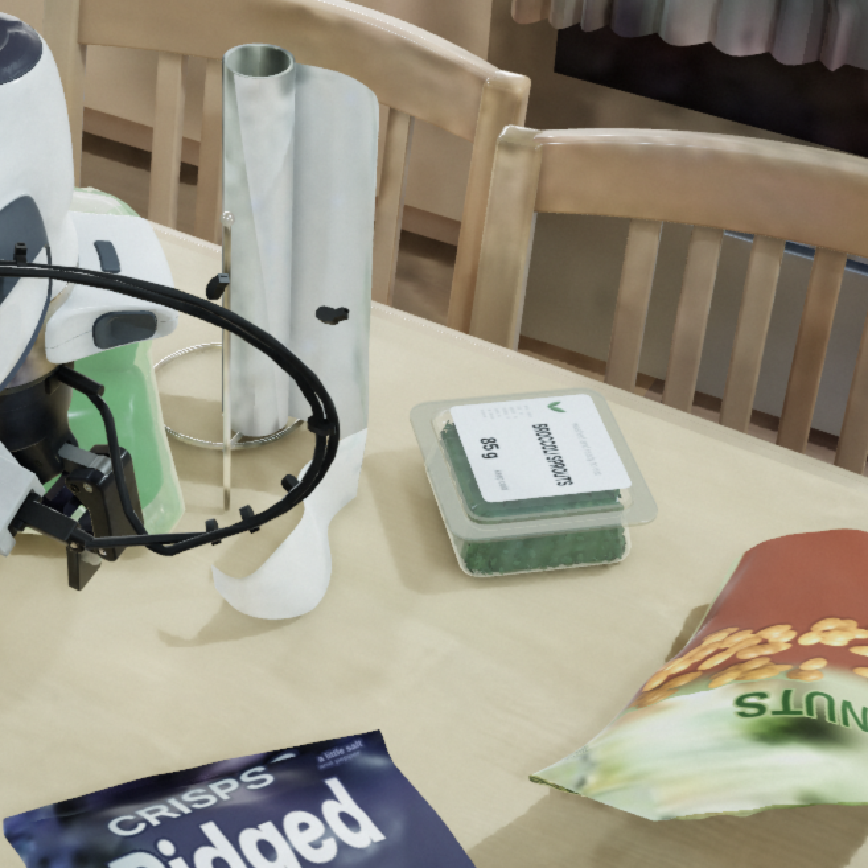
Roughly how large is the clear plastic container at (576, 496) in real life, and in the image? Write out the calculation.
Actual span ~ 13.4 cm
Edge pixels: (433, 491), (639, 468)
Apparent span = sqrt((639 - 433)**2 + (491 - 468)**2) = 207 px
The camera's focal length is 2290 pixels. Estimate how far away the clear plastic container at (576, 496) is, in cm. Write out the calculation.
Distance = focal length * actual span / apparent span = 2290 * 13.4 / 207 = 148.2 cm
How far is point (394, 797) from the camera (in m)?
1.17
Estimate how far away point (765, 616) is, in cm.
130.1
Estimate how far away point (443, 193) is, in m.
2.98
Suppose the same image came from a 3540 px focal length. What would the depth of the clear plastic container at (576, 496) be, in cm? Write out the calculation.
Distance = focal length * actual span / apparent span = 3540 * 13.4 / 207 = 229.2 cm
